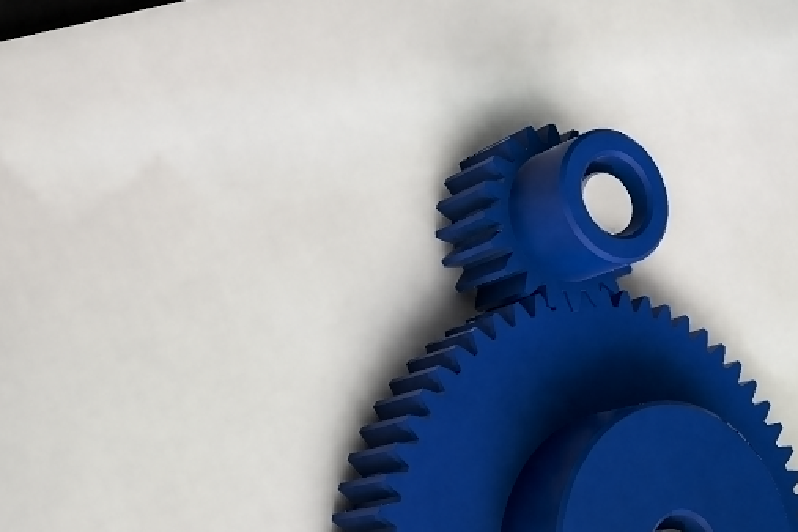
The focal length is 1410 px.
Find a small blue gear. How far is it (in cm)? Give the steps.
Location: (526, 252)
Endpoints: (448, 219), (668, 216)
Apparent size = √((668 - 448)² + (219 - 216)²) = 220 px
Real size ≈ 2.6 cm
Depth = focal length · real size / apparent size = 1410 · 2.6 / 220 = 16.7 cm
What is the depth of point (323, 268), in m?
0.156
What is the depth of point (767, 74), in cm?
21.0
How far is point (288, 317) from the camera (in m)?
0.151
